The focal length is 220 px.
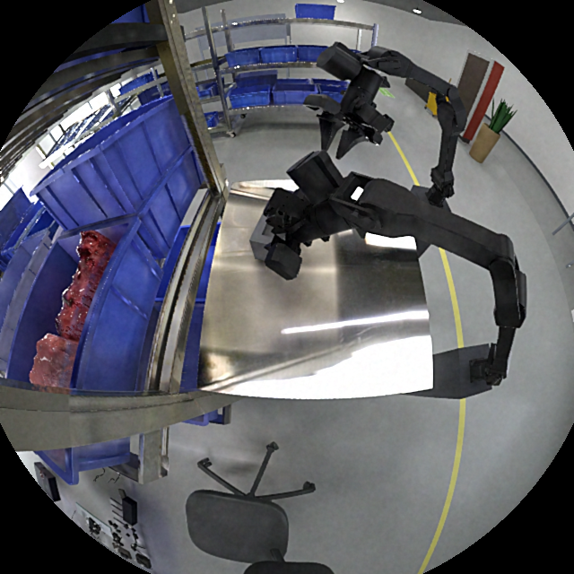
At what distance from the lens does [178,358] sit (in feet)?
1.368

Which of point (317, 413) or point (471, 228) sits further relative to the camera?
point (317, 413)

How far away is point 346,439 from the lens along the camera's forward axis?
978 millimetres

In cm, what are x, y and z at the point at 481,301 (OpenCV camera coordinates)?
(152.3, 11.6, 123.8)

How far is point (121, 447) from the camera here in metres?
0.245

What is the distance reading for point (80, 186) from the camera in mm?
272

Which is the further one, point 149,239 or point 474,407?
point 474,407

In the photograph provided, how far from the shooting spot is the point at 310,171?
0.257m

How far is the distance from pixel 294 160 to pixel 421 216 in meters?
1.982

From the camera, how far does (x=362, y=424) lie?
3.299 ft

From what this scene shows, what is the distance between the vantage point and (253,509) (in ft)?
1.588

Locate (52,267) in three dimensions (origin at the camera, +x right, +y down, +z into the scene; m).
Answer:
(-0.621, -0.051, 0.337)

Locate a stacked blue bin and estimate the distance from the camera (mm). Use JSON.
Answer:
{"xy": [108, 191], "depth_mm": 295}

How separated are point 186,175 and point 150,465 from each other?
0.747 metres

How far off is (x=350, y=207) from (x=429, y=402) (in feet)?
4.478

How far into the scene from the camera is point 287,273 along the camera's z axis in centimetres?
35.9

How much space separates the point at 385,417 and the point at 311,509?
72.5 centimetres

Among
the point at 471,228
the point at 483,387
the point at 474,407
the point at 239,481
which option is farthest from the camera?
the point at 474,407
